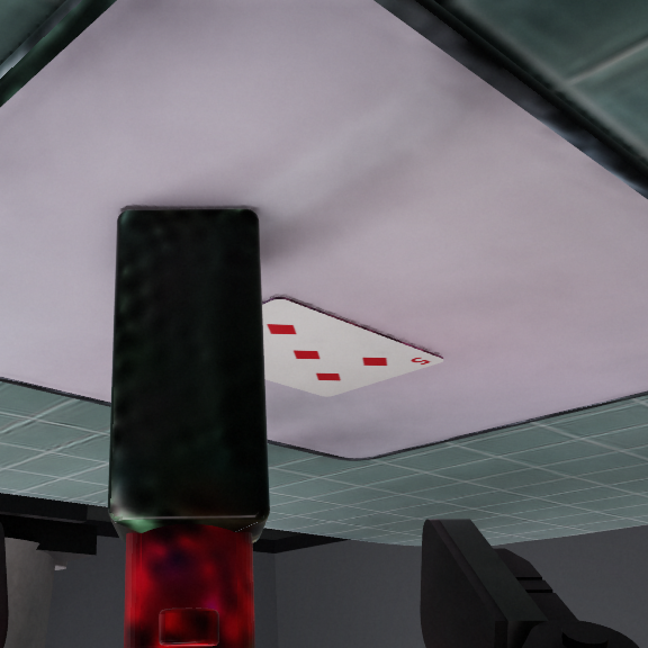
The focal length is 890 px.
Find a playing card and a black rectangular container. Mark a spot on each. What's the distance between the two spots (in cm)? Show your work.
Playing card: pixel (368, 354), depth: about 31.4 cm
Black rectangular container: pixel (210, 504), depth: about 19.2 cm
Difference across the image: about 6.4 cm
Depth difference = 31.4 - 19.2 = 12.2 cm
Distance = sqrt(difference across the image^2 + depth difference^2) = sqrt(6.4^2 + 12.2^2) = 13.8 cm
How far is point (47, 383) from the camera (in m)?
0.346
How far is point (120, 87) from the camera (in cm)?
17.7
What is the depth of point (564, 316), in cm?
28.7
